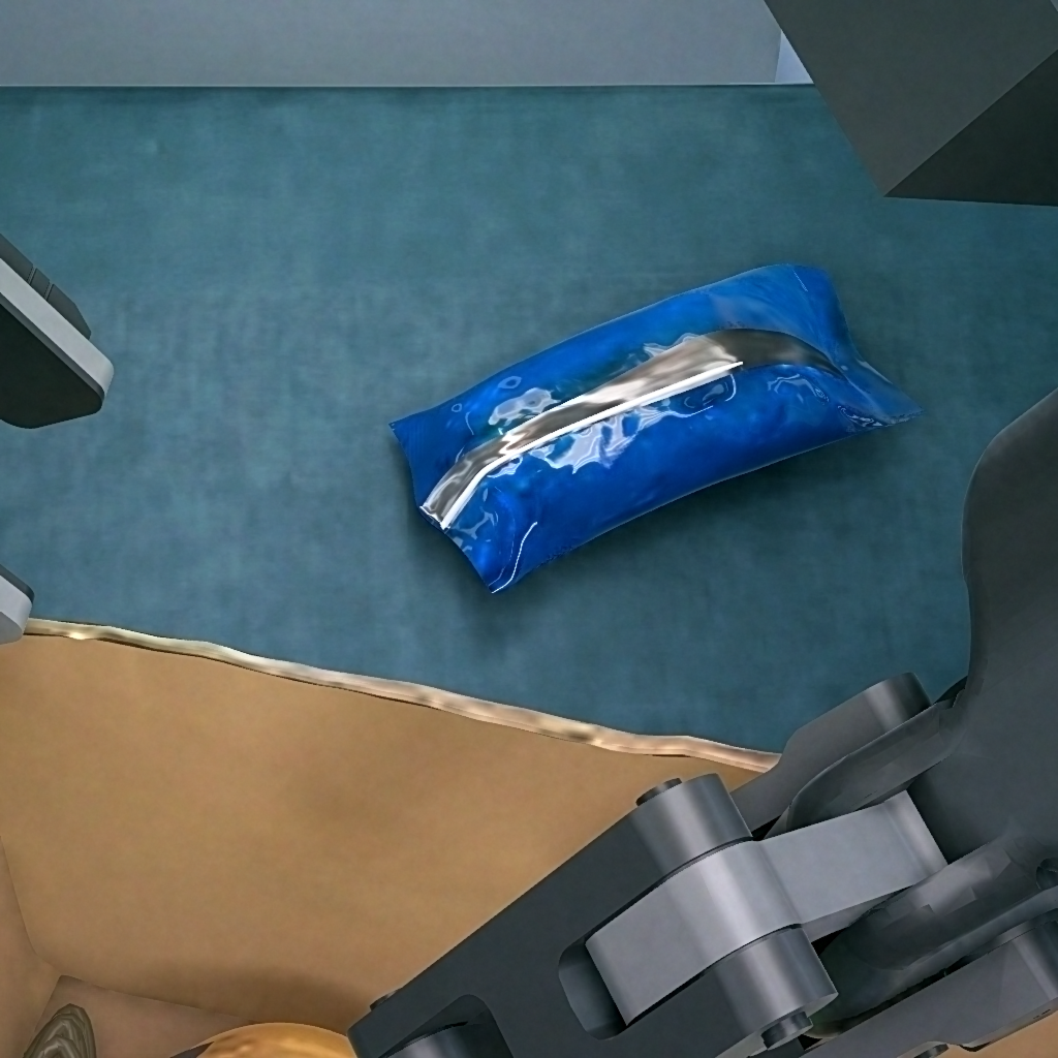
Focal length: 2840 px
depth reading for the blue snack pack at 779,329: 65.2cm
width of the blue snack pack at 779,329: 4.5cm
